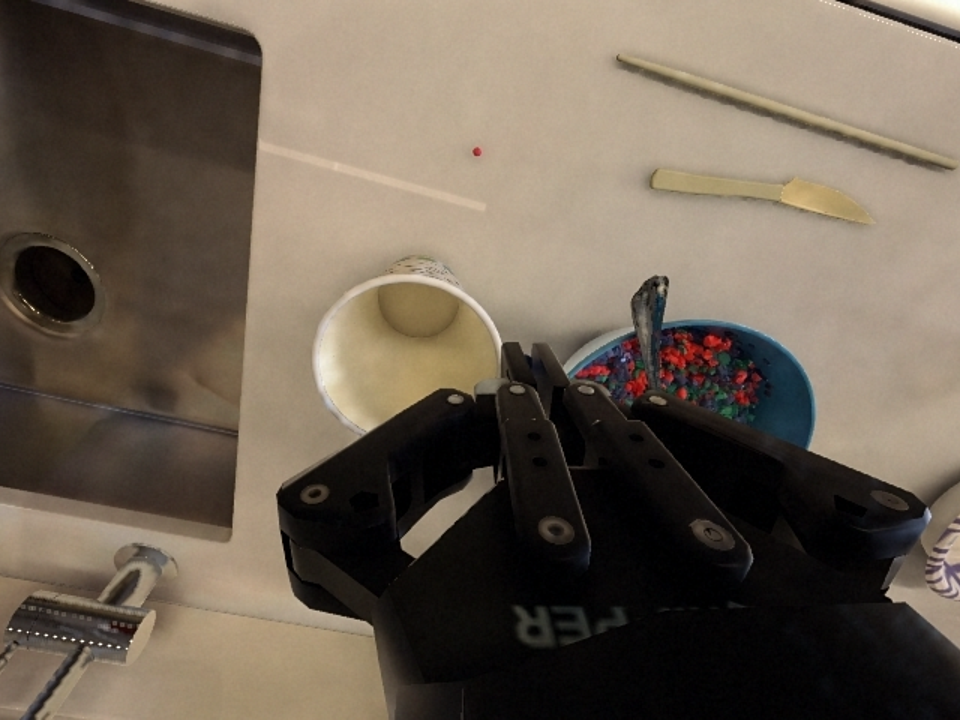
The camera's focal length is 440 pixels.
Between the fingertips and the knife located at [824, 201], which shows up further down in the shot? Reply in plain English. The fingertips are further down in the shot.
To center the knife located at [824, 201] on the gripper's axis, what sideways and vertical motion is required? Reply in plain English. To line the gripper up with the knife located at [824, 201] in its own frame, it should move 20.7 centimeters right and 5.2 centimeters up.
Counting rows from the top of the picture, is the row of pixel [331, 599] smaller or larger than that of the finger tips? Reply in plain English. The row number is larger for pixel [331, 599].
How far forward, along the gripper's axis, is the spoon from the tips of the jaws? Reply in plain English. 6.3 centimeters more.
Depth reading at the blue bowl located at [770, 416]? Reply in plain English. The camera is 29.2 centimeters from the blue bowl located at [770, 416].
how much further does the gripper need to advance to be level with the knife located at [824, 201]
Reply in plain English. 13.4 centimeters.
